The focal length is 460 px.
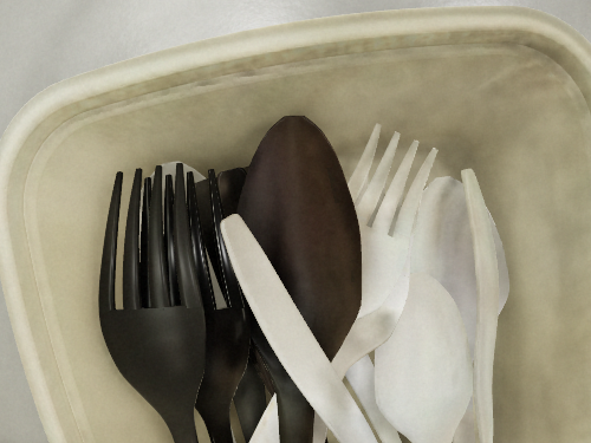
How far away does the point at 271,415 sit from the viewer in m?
0.119

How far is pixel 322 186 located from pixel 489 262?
0.177ft

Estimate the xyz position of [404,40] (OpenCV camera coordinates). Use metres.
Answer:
(0.022, -0.038, 0.090)

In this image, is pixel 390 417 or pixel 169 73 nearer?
pixel 169 73

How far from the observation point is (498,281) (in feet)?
0.411

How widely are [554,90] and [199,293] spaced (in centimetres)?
9.9

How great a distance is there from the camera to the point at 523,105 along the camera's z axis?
10.7 cm

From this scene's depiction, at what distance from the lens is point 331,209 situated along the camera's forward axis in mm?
115

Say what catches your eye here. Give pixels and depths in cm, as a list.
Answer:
- white plastic spoon [435, 389]: 12.0 cm
- white plastic fork [382, 273]: 12.2 cm
- black plastic fork [166, 339]: 10.4 cm

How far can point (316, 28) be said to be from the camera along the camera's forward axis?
0.088 metres

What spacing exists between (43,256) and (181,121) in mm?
46

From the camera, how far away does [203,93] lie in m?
0.096

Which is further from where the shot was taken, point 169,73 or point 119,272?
point 119,272

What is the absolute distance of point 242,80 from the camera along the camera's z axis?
95 millimetres

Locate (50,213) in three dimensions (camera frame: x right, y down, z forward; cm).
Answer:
(-6.0, -0.3, 10.2)

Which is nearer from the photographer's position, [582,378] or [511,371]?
[582,378]

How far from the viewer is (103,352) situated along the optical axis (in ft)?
0.363

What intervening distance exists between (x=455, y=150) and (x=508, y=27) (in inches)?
2.12
